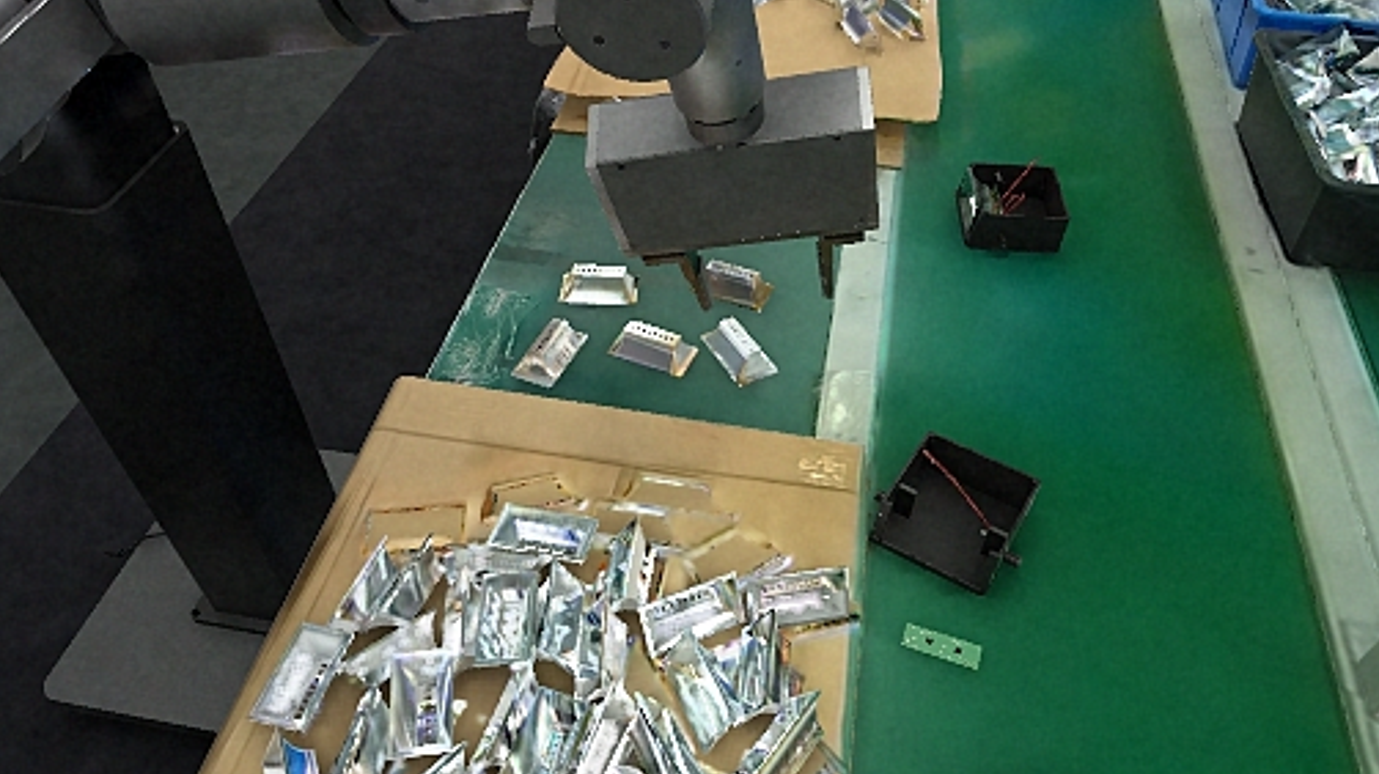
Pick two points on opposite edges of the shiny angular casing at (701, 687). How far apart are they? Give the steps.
True span ≈ 6.2 cm
Edges: (678, 639), (724, 732)
Span in the image = √((724 − 678)² + (732 − 639)²) = 104 px
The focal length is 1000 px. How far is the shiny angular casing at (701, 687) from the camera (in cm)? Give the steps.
Depth = focal length × true span / span in the image = 1000 × 6.2 / 104 = 59.6 cm
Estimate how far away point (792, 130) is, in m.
0.511
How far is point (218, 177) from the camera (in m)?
2.221
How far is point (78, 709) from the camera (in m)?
1.341
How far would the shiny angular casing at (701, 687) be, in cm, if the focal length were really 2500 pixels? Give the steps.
Depth = focal length × true span / span in the image = 2500 × 6.2 / 104 = 149.0 cm
